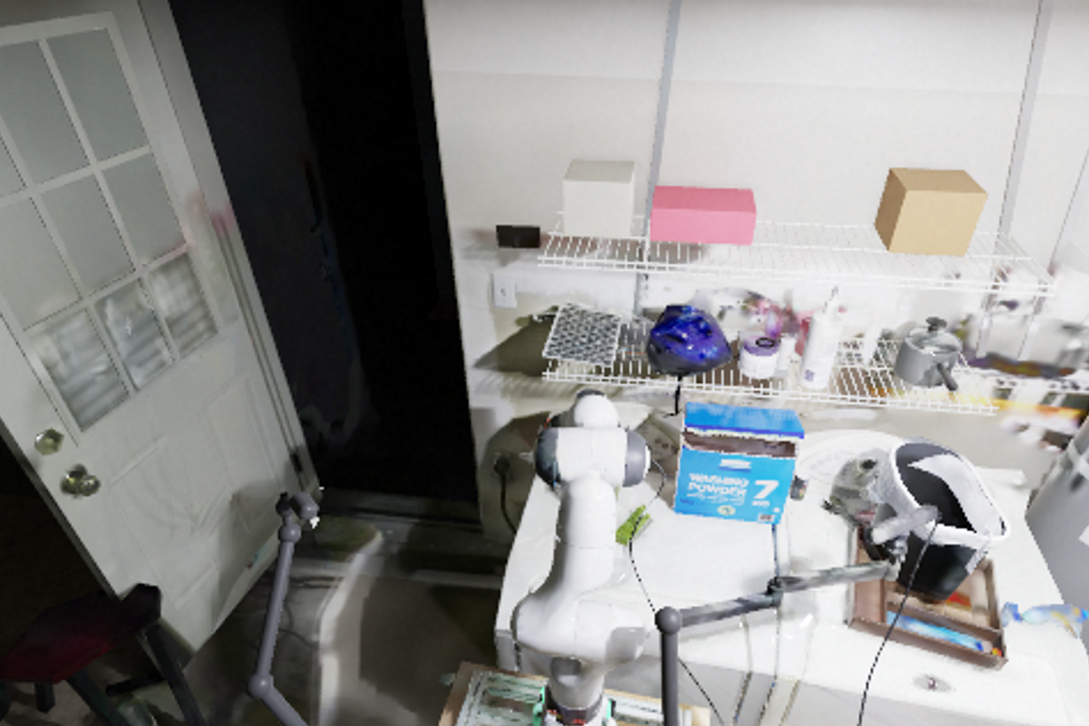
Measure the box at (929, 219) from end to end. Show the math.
True size ≈ 21.1 cm
Edges: (927, 254), (933, 170)
Size in the image = √((933 − 927)² + (254 − 170)²) = 84 px
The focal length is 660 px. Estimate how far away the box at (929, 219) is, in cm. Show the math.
Depth = focal length × true size ÷ size in the image = 660 × 21.1 ÷ 84 = 165.8 cm
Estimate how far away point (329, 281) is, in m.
2.951
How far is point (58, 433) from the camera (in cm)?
169.0
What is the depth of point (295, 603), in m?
2.669
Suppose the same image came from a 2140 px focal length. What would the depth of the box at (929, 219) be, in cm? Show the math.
Depth = focal length × true size ÷ size in the image = 2140 × 21.1 ÷ 84 = 537.5 cm
